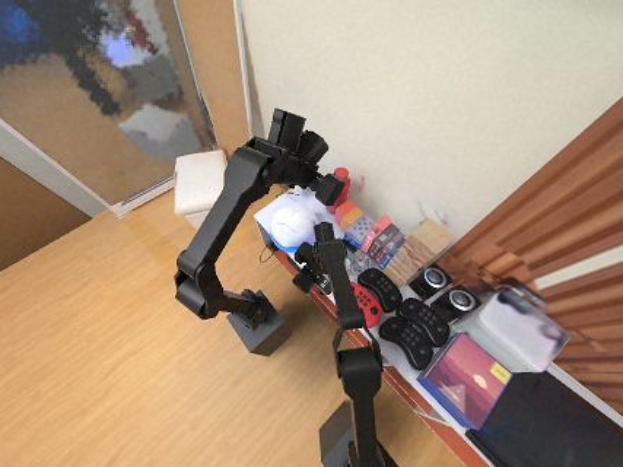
Which of the speaker at [450, 310] and the game case at [483, 386] is at the greater distance from the camera?
Options: the game case | the speaker
Answer: the speaker
How far away from the viewer does the translucent storage box at [495, 346] sit?
Options: 124cm | 61cm
Answer: 61cm
60cm: is the black controller at [372, 280] farther than that from the camera?
Options: Yes | No
Answer: Yes
